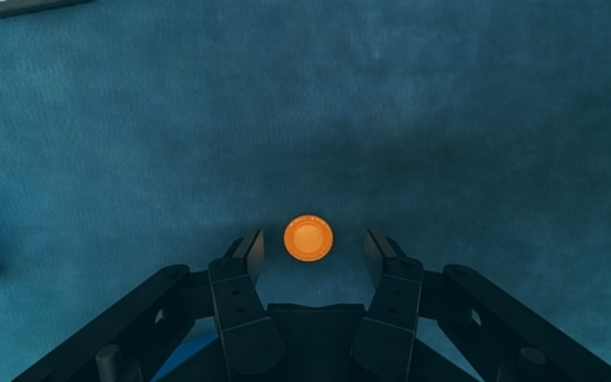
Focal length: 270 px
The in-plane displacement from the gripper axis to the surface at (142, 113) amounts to 3.9in left and 2.9in up.
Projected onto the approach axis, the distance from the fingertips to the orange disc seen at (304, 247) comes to 0.5in.
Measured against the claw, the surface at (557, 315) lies right.
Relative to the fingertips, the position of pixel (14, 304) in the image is lower.
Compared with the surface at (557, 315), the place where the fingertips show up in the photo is higher.
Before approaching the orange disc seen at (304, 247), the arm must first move 0.2in left and 0.2in down.
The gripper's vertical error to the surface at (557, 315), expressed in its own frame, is 2.4in down.
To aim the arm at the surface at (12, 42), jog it 6.5in left and 4.4in up.
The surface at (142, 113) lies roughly 4.9in from the fingertips.
